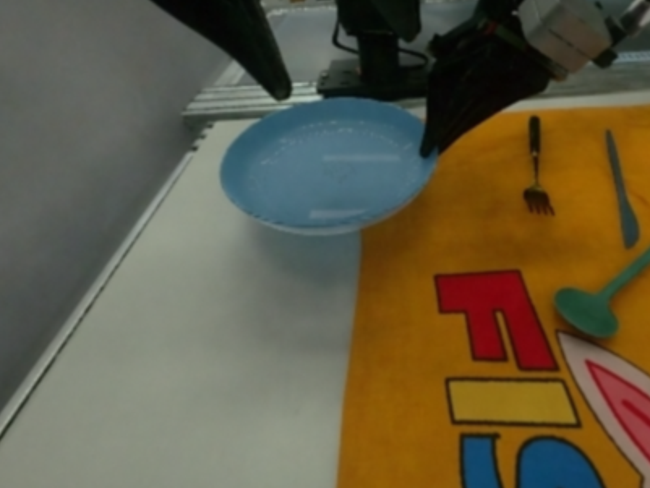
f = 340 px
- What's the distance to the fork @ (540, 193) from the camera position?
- 298 mm
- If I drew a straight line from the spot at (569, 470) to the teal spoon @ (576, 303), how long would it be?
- 104 mm
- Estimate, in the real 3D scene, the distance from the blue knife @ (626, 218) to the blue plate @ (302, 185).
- 303 mm
